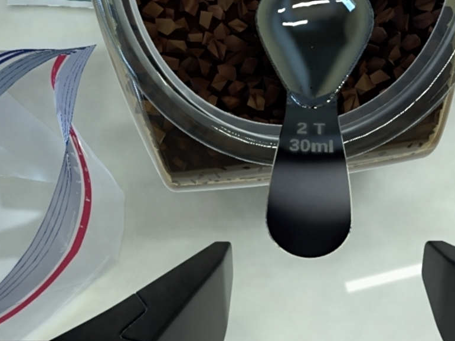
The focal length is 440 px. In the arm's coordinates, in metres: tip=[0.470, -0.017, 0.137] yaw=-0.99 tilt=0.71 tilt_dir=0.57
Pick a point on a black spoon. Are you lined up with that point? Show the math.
Black spoon: at (297, 14)
Going straight down, the gripper lands at: (303, 309)
Error right in the picture ≈ -0.004 m
Error up in the picture ≈ 0.115 m
Picture right, in the arm's axes = (cos(yaw), sin(yaw)) = (cos(-0.99), sin(-0.99)) = (0.549, -0.836)
Picture up, in the arm's axes = (-sin(yaw), cos(yaw)) = (0.836, 0.549)
Move = error right × picture right + error up × picture up = -0.004 × (0.549, -0.836) + 0.115 × (0.836, 0.549) = (0.094, 0.066) m
New position = tip + move = (0.470, -0.017) + (0.094, 0.066) = (0.564, 0.049) m
Distance to move = √(0.094² + 0.066²) = 0.115 m
Lined up (within 0.02 m)? 0.115 ≥ 0.02, so no
